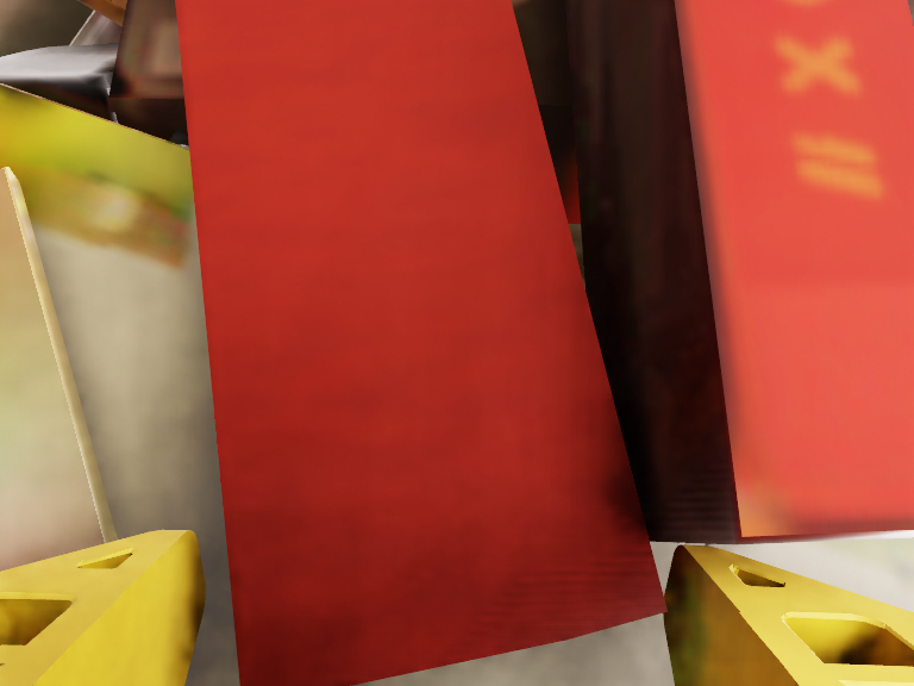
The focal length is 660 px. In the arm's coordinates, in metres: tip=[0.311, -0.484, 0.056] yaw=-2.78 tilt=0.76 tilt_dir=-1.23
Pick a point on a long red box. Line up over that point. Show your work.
Long red box: at (473, 363)
Going straight down, the gripper lands at: (436, 555)
Error right in the image: about 0.004 m
Error up in the image: about 0.026 m
Image right, in the arm's axes = (cos(yaw), sin(yaw)) = (cos(-2.78), sin(-2.78)) = (-0.935, -0.354)
Image up, in the arm's axes = (-sin(yaw), cos(yaw)) = (0.354, -0.935)
Move = error right * image right + error up * image up = 0.004 * (-0.935, -0.354) + 0.026 * (0.354, -0.935) = (0.005, -0.026) m
Goal = tip + move = (0.311, -0.484) + (0.005, -0.026) = (0.316, -0.510) m
Length of the move = sqrt(0.005^2 + (-0.026)^2) = 0.026 m
Lined up before the move (within 0.02 m)? 0.026 >= 0.02, so no
